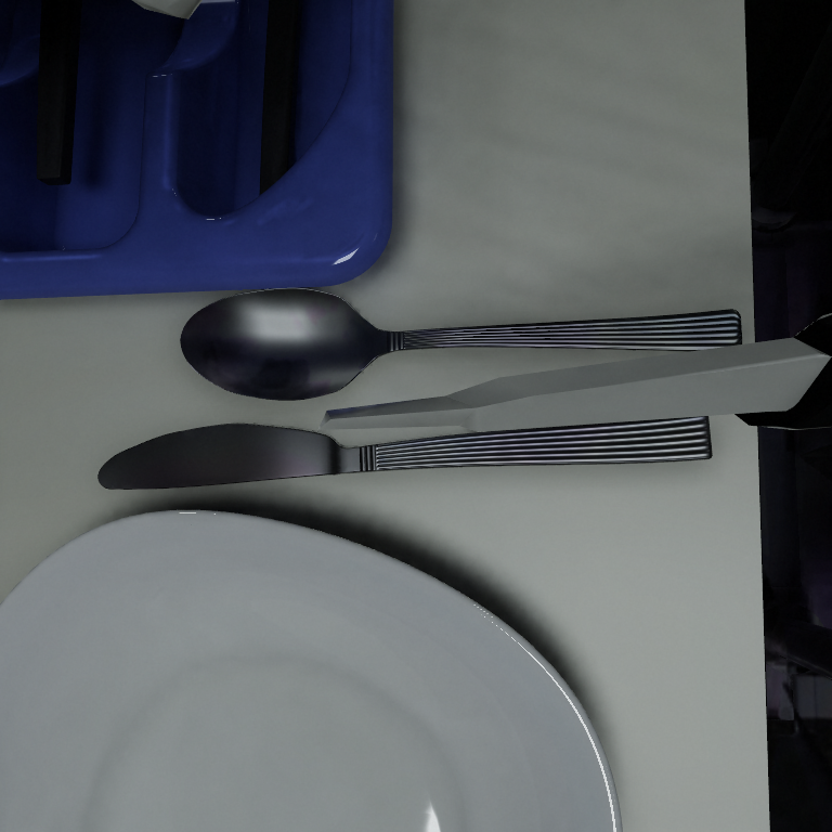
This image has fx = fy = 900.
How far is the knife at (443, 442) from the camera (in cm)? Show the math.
Actual size: about 20.4 cm
Edges: (107, 460), (709, 429)
Size in the image = sqrt((709 - 107)^2 + (460 - 429)^2) = 603 px
Depth = focal length * actual size / size in the image = 900 * 20.4 / 603 = 30.4 cm
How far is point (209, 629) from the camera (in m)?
0.293
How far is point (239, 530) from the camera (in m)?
0.269
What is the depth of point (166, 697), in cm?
30.1
